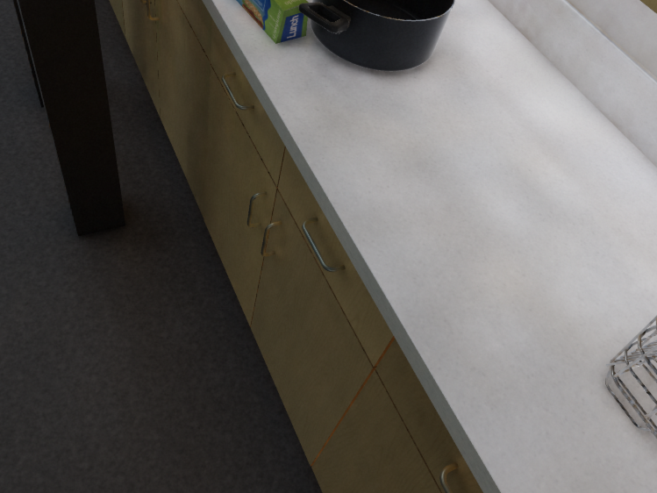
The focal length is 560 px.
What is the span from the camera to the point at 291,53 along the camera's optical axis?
96.5 centimetres

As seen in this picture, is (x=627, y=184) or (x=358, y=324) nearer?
(x=358, y=324)

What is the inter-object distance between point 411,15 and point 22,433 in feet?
4.217

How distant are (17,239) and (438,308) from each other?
138.9cm

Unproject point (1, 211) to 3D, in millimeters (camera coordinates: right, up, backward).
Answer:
(-987, 104, -1655)

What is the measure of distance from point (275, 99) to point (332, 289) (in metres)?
0.320

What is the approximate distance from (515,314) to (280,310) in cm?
58.7

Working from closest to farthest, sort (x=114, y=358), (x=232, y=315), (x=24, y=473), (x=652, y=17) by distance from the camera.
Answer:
(x=652, y=17) → (x=24, y=473) → (x=114, y=358) → (x=232, y=315)

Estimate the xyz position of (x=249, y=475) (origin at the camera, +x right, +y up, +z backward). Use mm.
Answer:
(-194, -560, -1362)

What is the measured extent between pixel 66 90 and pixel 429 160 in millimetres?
878

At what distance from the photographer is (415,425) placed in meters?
0.786

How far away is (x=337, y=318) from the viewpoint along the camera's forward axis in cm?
93.5

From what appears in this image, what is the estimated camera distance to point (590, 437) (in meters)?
0.646

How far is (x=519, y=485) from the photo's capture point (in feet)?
1.952

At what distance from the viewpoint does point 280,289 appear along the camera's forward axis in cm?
116.4

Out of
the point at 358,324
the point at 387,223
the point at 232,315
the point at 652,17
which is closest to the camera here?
the point at 387,223

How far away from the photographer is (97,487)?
127.6 cm

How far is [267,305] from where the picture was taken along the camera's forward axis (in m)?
1.272

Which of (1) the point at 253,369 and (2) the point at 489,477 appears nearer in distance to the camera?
(2) the point at 489,477

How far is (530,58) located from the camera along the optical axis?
1.111 meters

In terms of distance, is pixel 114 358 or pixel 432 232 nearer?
pixel 432 232

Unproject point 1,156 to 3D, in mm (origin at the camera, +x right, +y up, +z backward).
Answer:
(-1059, 291, -1776)

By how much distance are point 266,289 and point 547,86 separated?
70.5 cm
